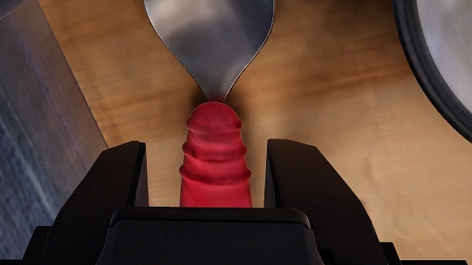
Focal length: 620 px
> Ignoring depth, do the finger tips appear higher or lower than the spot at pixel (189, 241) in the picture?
higher
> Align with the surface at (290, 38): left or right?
right
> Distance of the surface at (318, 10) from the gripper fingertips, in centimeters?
5
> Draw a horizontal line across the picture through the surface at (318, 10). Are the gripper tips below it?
yes
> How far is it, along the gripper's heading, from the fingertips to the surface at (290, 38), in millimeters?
13
